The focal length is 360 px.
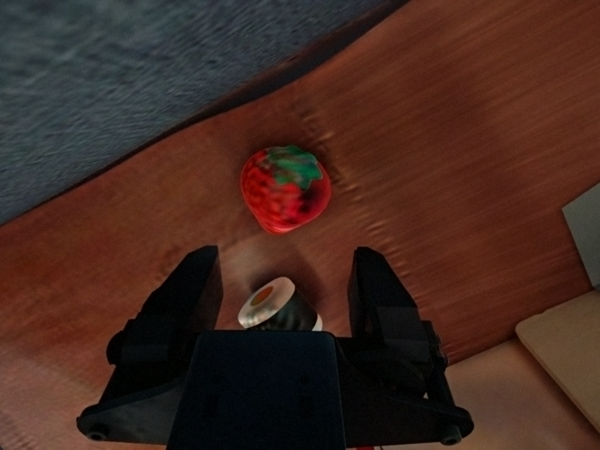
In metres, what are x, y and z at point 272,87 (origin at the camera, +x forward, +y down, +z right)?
(0.247, -0.093, -0.018)

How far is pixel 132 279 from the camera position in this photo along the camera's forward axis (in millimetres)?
223

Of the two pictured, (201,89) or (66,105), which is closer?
(66,105)

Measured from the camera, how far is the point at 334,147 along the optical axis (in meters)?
0.19

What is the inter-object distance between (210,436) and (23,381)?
0.888 ft

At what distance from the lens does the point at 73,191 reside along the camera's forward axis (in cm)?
21.0

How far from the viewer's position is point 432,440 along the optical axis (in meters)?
0.10

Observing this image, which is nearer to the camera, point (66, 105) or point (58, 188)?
point (66, 105)

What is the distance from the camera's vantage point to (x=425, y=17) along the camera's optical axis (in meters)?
0.17

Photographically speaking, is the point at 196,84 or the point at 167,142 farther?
the point at 167,142

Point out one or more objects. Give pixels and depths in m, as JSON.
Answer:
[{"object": "red strawberry toy", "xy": [282, 183], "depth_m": 0.162}]

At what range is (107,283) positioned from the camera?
225mm

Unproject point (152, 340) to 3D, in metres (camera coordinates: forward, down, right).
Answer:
(0.105, 0.033, -0.043)

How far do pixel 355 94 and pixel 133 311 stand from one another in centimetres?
18.5

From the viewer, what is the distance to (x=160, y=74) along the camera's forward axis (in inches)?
4.49

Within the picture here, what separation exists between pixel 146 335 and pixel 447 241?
0.530ft

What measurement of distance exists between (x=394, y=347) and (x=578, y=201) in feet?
0.51

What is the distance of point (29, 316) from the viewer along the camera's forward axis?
23.6cm
